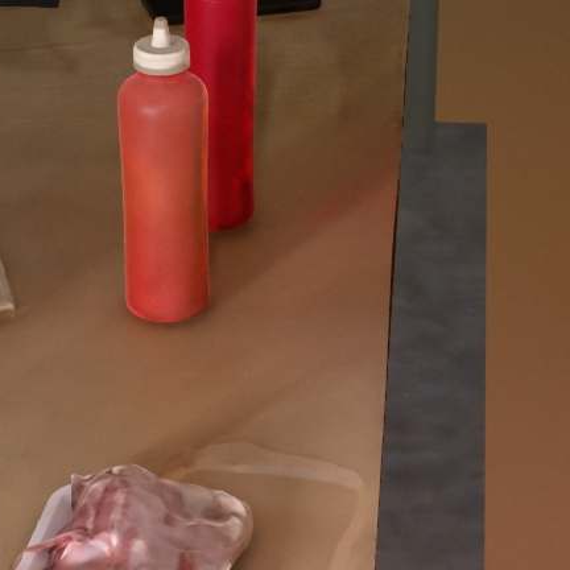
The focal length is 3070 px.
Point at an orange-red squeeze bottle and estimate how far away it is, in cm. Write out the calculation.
Location: (176, 173)
Opposite edges: (122, 195), (207, 195)
Size in the image = 207 - 122 = 85 px
Actual size ≈ 6.5 cm
Distance = focal length × actual size / size in the image = 3070 × 6.5 / 85 = 234.8 cm
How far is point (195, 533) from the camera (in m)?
2.097
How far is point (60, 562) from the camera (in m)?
2.084
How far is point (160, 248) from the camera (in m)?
2.377
